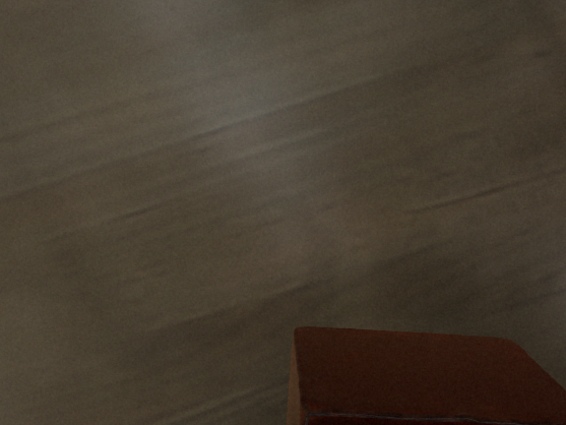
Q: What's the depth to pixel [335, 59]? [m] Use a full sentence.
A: In this image, the depth of pixel [335, 59] is roughly 0.226 metres.
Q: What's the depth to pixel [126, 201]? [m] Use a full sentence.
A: In this image, the depth of pixel [126, 201] is roughly 0.228 metres.
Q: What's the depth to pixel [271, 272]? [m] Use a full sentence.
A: In this image, the depth of pixel [271, 272] is roughly 0.233 metres.
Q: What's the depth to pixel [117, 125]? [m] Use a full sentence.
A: In this image, the depth of pixel [117, 125] is roughly 0.225 metres.
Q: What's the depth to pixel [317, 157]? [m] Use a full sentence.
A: In this image, the depth of pixel [317, 157] is roughly 0.229 metres.
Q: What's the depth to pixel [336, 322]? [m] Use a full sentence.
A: In this image, the depth of pixel [336, 322] is roughly 0.236 metres.
